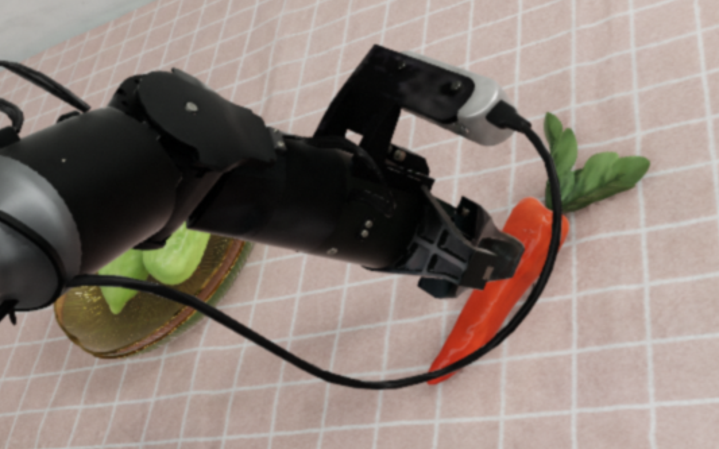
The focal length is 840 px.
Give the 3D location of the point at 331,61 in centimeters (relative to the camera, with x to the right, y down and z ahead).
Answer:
(-2.8, -16.1, 82.8)

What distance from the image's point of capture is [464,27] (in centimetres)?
74.1

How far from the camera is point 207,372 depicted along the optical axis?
70.3 centimetres

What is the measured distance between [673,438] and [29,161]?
14.49 inches

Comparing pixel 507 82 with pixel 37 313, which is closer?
pixel 507 82

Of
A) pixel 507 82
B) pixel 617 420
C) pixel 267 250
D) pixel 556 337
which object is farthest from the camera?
pixel 267 250

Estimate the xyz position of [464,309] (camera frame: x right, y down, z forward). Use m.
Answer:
(0.071, 0.057, 0.560)

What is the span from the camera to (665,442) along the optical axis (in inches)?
18.40

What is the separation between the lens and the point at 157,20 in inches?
42.79

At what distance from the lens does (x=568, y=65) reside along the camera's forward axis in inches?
25.50

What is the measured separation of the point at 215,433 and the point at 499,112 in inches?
15.86

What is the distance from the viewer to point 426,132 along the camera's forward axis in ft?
2.302

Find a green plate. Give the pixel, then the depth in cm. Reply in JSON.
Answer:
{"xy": [185, 324], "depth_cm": 69.6}

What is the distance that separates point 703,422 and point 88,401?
546mm

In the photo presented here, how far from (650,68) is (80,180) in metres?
0.447

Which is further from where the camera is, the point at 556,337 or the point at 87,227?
the point at 556,337

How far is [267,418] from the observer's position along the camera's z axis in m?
0.642

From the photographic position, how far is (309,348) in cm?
65.6
